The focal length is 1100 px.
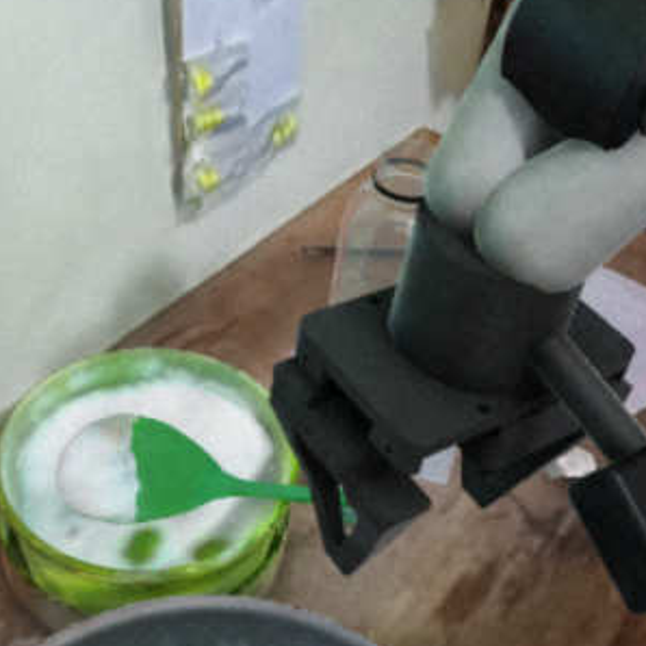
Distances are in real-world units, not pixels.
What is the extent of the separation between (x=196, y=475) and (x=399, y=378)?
26.7 cm

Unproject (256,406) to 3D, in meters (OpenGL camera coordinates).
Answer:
(-0.037, -0.048, -0.630)

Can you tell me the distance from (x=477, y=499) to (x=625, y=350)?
0.103 m

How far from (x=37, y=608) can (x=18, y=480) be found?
2.85 inches

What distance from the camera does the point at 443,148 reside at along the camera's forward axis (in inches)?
13.11

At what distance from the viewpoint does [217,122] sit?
0.664m

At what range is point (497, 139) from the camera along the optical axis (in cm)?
32.3

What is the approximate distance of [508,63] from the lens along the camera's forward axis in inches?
12.62

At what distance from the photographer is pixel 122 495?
1.931ft

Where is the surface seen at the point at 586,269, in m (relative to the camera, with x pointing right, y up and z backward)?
(0.076, 0.015, -0.316)

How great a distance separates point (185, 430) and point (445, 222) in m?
0.327

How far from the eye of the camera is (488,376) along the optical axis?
0.341 metres

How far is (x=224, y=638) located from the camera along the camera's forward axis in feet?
1.393

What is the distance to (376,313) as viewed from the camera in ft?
1.210

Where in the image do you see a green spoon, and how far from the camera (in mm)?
(120, 462), 602 mm
